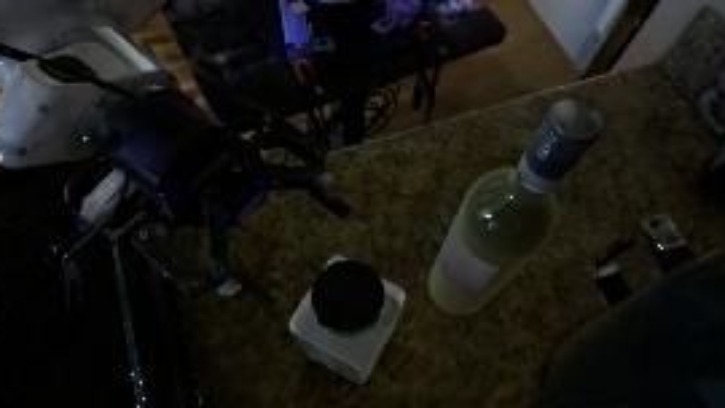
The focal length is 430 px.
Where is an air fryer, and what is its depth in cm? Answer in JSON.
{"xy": [594, 358], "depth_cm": 36.1}
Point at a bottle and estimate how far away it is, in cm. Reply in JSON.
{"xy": [492, 205], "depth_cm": 30.7}
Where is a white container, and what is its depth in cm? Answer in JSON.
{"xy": [339, 350], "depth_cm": 33.5}
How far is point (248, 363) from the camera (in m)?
0.443
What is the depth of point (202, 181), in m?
0.316
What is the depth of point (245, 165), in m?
0.324
